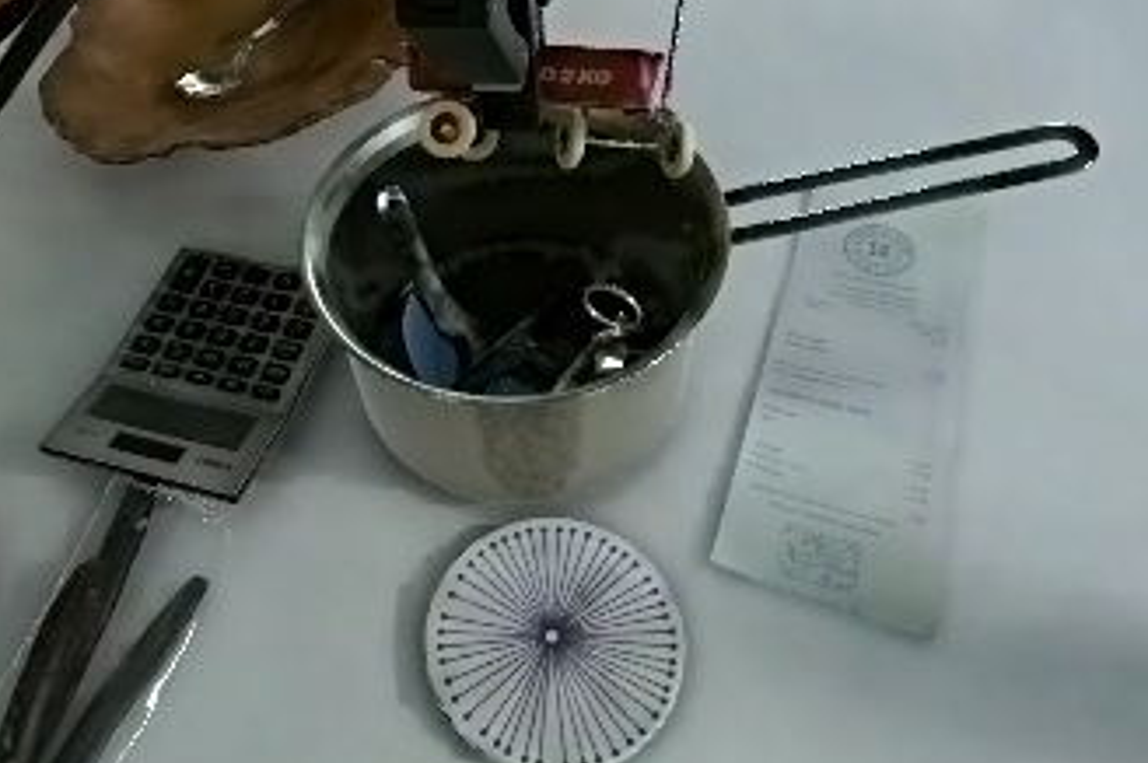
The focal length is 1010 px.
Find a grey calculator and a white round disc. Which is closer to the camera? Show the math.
Grey calculator: pixel (211, 425), depth ~ 47.0 cm
White round disc: pixel (586, 656), depth ~ 39.9 cm
Depths: 39.9 < 47.0
Closer: white round disc
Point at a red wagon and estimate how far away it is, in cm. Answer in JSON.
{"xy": [593, 68], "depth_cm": 36.2}
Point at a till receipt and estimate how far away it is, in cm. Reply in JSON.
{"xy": [838, 505], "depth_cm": 43.2}
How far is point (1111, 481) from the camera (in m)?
0.43
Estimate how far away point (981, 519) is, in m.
0.42
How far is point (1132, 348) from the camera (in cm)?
46.5
